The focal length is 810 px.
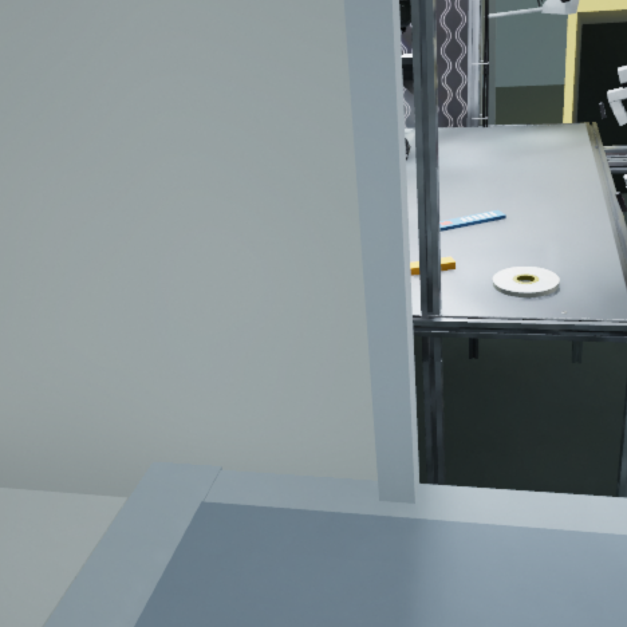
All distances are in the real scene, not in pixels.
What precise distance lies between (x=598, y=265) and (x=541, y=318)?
0.224m

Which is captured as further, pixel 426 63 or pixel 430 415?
pixel 430 415

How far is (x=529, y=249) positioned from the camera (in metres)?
1.475

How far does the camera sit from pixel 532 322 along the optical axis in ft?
4.042

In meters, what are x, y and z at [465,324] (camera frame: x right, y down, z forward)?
(0.238, 0.018, 1.257)

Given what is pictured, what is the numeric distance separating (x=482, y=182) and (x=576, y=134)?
1.519 ft

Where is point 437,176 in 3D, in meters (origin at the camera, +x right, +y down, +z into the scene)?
(0.182, -0.201, 1.181)

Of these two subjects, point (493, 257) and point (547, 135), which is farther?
point (547, 135)

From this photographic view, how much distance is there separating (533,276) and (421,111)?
37.4 cm

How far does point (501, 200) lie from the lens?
68.08 inches

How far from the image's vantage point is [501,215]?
1624 mm

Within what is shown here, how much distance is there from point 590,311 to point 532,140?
3.322 feet

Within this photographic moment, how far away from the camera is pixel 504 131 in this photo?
7.306ft

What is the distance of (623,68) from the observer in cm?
188.0

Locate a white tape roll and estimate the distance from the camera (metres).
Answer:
[504,283], 1.334 metres

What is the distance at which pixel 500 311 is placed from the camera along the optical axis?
126.7 centimetres

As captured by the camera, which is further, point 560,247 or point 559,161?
point 559,161

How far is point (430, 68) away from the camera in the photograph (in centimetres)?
110.8
